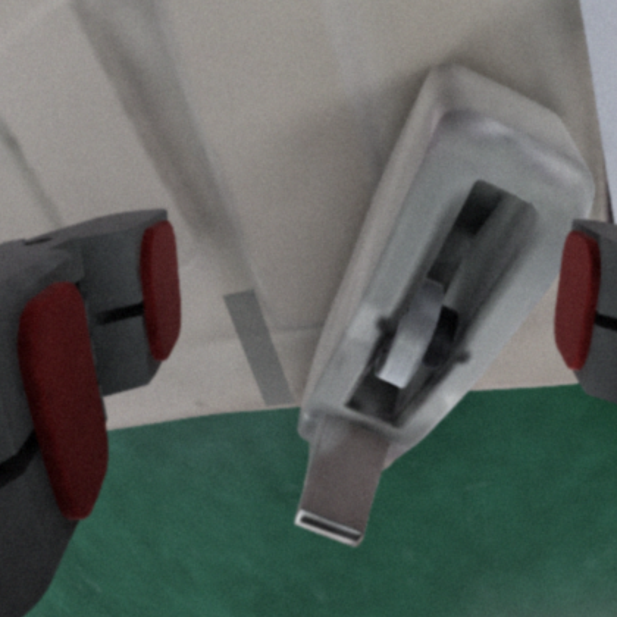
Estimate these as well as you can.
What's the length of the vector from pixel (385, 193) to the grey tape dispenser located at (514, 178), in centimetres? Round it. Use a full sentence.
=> Going straight from pixel (385, 193) to the grey tape dispenser located at (514, 178) covers 8 cm.
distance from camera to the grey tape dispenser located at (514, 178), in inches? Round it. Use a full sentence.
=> Measured from the camera, the grey tape dispenser located at (514, 178) is 6 in away.
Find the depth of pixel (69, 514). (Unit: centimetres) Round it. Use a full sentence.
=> The camera sees pixel (69, 514) at a depth of 6 cm.
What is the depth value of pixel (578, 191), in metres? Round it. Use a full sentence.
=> In this image, the depth of pixel (578, 191) is roughly 0.15 m.
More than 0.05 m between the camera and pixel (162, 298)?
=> Yes
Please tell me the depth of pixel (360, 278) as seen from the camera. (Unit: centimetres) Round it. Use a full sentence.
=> Pixel (360, 278) has a depth from the camera of 22 cm.
